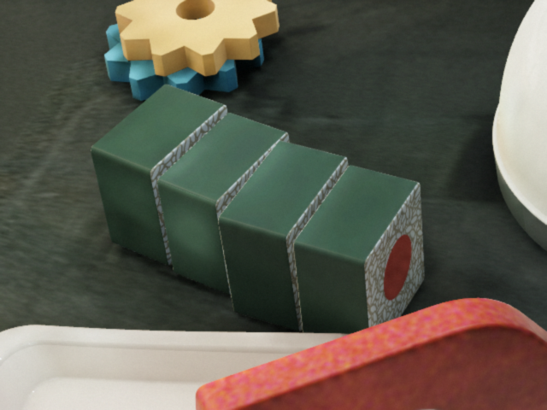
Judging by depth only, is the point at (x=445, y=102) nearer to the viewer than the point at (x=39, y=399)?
no

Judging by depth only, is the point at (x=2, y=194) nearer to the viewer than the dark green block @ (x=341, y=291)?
no

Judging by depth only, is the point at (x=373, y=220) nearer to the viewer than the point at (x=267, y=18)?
yes

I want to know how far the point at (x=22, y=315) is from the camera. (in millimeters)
532 mm

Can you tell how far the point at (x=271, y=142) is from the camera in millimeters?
522 mm

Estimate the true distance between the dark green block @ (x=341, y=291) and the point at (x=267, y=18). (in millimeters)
143 mm

